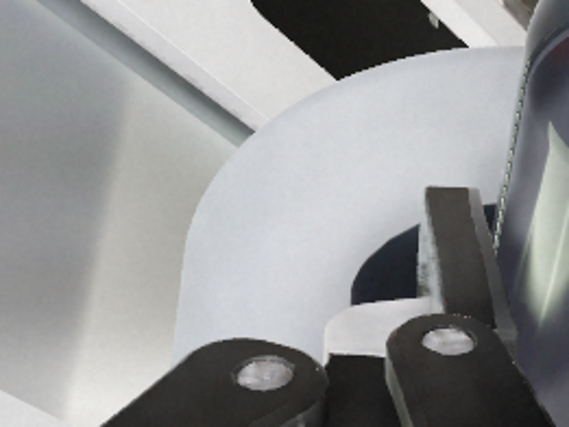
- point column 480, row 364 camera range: 12.1 centimetres
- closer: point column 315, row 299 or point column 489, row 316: point column 489, row 316
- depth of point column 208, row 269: 23.1 centimetres
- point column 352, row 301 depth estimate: 19.3 centimetres
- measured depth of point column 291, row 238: 21.3 centimetres
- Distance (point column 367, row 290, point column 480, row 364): 7.0 centimetres
